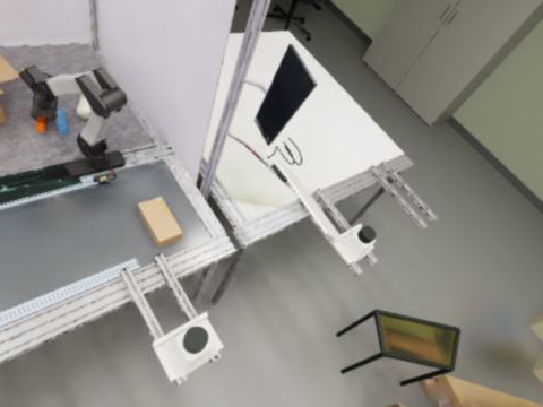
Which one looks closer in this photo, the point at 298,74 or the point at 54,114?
the point at 298,74

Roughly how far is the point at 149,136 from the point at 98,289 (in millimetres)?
708

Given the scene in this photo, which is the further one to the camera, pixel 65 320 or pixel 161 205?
pixel 161 205

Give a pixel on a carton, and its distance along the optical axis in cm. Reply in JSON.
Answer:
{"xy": [152, 218], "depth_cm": 128.6}

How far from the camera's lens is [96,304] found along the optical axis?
3.627ft

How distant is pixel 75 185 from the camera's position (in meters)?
1.308

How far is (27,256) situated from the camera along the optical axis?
1121mm

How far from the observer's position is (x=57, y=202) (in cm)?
125.1

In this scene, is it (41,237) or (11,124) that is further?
(11,124)

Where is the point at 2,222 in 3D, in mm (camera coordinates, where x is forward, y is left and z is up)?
(1155, 868, -60)

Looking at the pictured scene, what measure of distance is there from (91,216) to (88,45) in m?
0.998

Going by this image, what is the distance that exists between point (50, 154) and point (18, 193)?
19.9cm

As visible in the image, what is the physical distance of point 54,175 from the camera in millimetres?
1306

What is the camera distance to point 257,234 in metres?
1.446

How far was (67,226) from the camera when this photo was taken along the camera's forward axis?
3.984 ft

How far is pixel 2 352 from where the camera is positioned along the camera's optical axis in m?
0.964

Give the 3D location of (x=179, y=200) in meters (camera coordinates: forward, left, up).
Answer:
(1.422, 0.375, 0.011)

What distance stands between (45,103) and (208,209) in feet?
2.218
